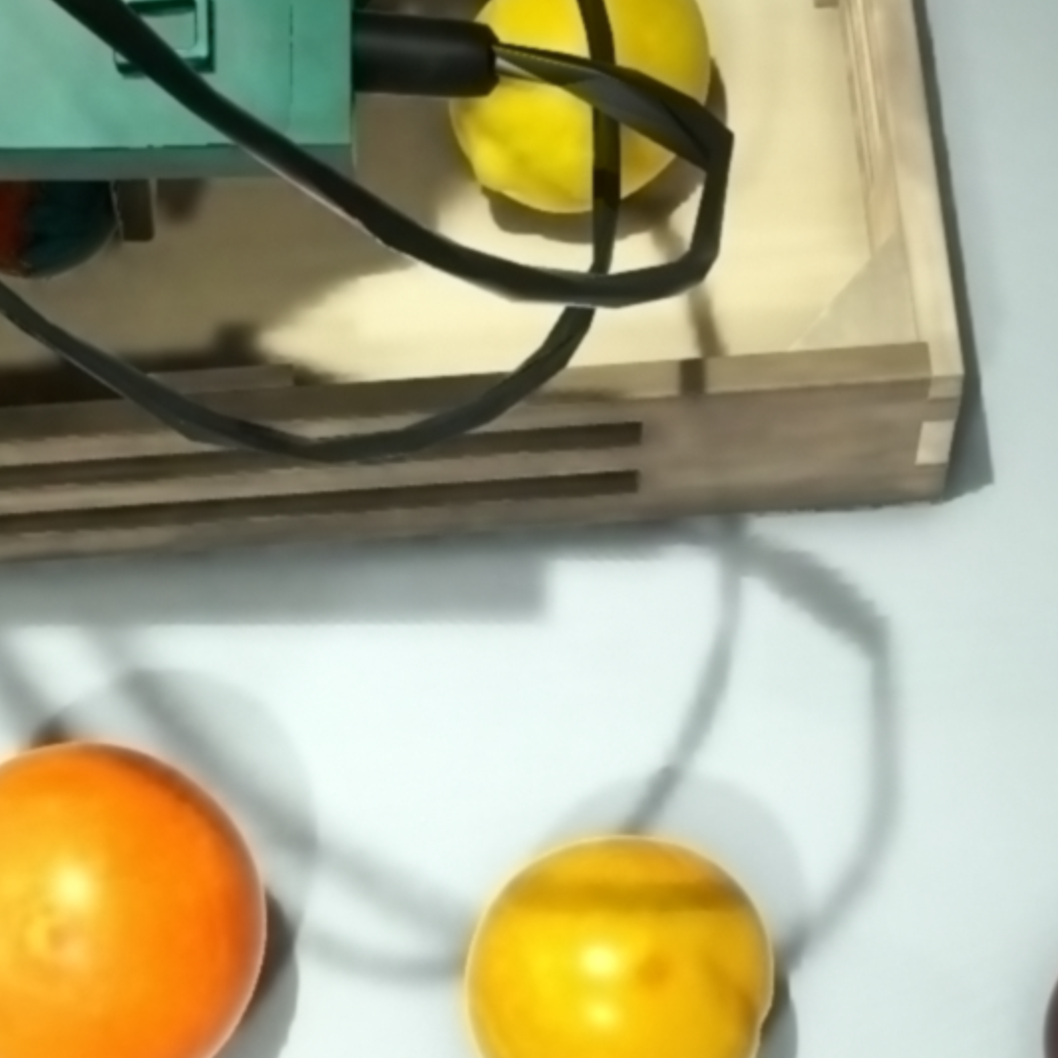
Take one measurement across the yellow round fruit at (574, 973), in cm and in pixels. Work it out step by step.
Actual span ≈ 5.8 cm
Opposite edges: (473, 940), (759, 1035)
Span in pixels = sqrt((759 - 473)^2 + (1035 - 940)^2) = 301 px
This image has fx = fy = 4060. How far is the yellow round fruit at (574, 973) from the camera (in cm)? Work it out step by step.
Distance = focal length * actual span / span in pixels = 4060 * 5.8 / 301 = 78.2 cm
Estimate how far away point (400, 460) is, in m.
0.849
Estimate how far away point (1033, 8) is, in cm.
92.9
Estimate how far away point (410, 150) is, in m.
0.916
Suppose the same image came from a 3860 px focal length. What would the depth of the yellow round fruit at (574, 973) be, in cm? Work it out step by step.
Distance = focal length * actual span / span in pixels = 3860 * 5.8 / 301 = 74.4 cm
